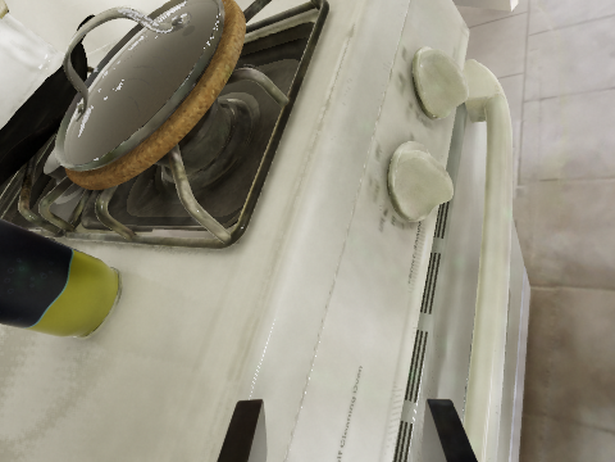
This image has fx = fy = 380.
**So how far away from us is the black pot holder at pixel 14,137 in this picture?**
446 millimetres

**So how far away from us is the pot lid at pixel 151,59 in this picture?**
269 millimetres

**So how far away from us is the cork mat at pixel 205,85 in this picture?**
237 millimetres

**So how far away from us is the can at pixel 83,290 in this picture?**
251 millimetres

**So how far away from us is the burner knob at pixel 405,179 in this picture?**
243 millimetres

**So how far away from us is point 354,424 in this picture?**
210 millimetres

